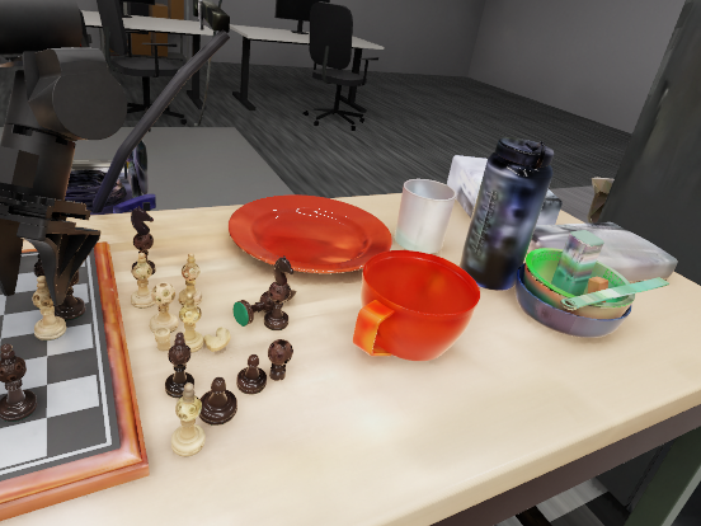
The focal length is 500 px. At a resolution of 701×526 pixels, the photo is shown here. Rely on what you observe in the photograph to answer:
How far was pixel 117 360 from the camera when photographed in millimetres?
494

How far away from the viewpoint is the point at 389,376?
1.830 feet

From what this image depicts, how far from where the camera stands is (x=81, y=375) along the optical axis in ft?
1.538

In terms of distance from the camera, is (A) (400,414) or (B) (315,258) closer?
(A) (400,414)

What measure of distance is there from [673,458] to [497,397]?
1.841ft

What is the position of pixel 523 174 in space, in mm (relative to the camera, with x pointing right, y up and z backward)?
(228, 118, -653)

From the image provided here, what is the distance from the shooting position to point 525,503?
1.889ft

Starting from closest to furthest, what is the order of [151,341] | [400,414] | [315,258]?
[400,414]
[151,341]
[315,258]

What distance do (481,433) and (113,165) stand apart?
0.765 m

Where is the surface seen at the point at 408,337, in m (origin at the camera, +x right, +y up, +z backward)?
(0.062, -0.079, -0.549)

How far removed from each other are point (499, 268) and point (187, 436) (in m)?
0.476

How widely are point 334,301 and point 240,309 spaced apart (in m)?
0.133

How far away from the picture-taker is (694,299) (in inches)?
32.06

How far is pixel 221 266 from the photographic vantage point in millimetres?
696

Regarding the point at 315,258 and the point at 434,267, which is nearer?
the point at 434,267

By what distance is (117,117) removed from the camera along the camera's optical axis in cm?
39.3

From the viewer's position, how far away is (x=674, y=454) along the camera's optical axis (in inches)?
35.39
